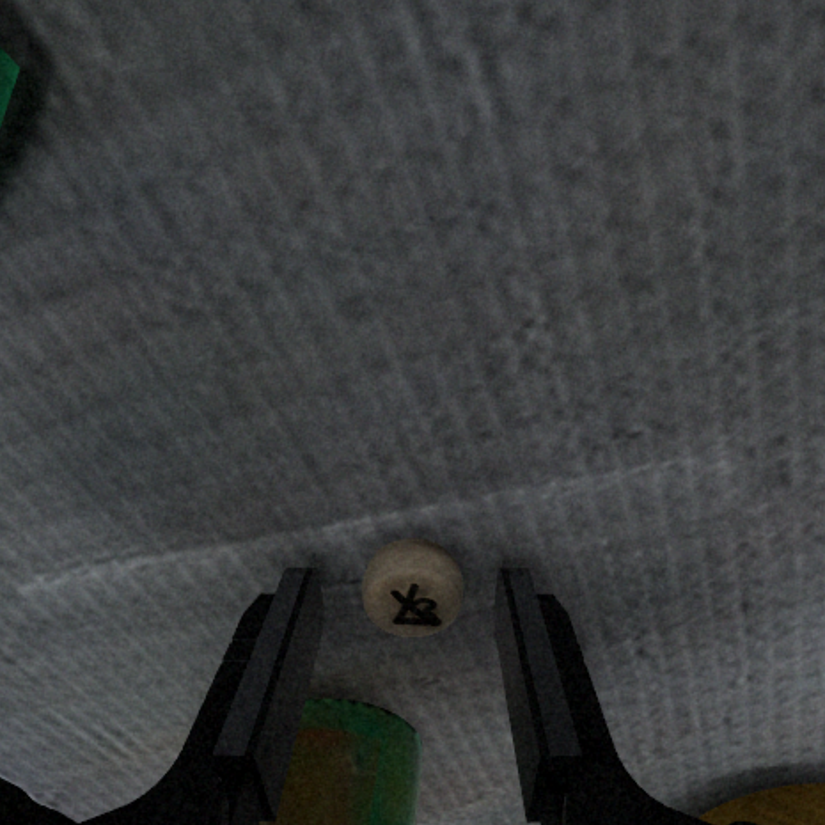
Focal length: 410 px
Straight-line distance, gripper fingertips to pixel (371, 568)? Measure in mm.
13
